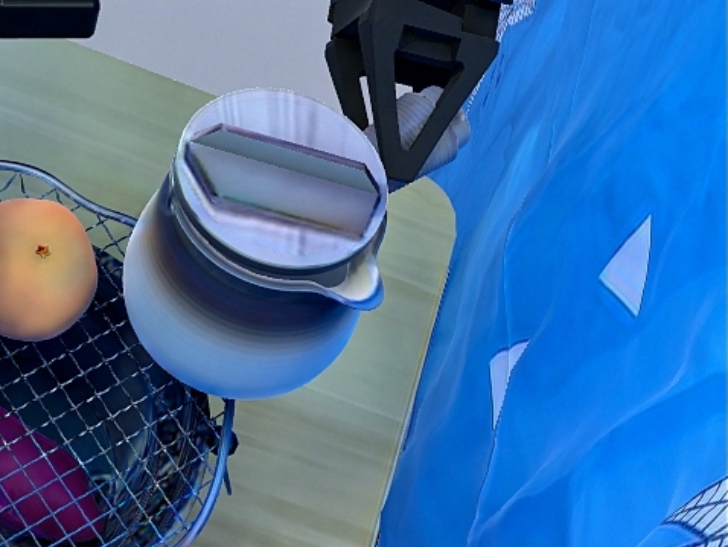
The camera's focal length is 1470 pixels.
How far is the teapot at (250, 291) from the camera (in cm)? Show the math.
Physical span: about 11.6 cm
Opposite edges: (123, 261), (359, 317)
Span in the image = sqrt((359 - 123)^2 + (317 - 261)^2) = 243 px
Distance from the camera = focal length * physical span / span in the image = 1470 * 11.6 / 243 = 70.2 cm
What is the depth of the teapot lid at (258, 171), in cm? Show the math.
Physical span: about 9.7 cm
Opposite edges: (182, 133), (377, 230)
Span in the image = sqrt((377 - 182)^2 + (230 - 133)^2) = 218 px
Distance from the camera = focal length * physical span / span in the image = 1470 * 9.7 / 218 = 65.4 cm
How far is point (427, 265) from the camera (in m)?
1.054
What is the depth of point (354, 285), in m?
0.656
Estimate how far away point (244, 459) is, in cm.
97.1
